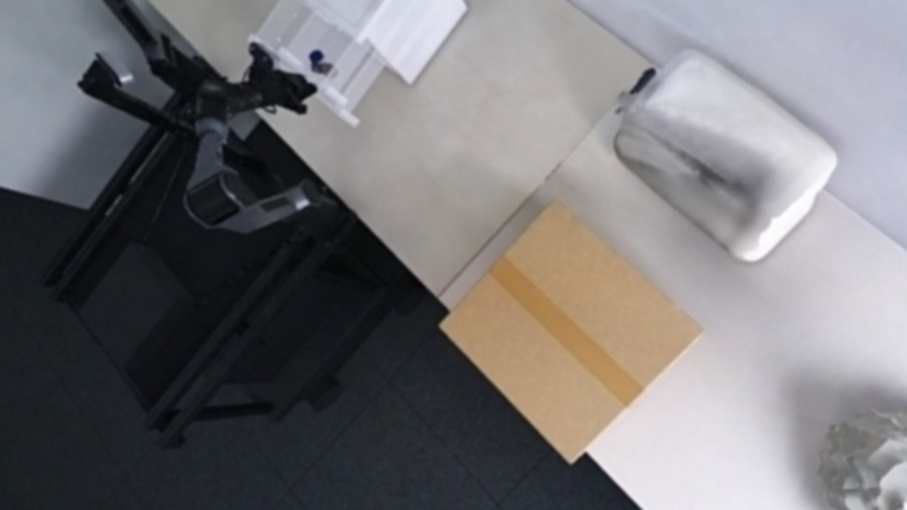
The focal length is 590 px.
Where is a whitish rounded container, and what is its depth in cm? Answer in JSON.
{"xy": [685, 115], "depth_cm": 97.3}
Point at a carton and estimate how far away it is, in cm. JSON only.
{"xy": [573, 352], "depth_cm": 105.2}
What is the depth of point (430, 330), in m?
2.173
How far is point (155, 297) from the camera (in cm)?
154.2
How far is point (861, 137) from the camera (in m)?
0.887
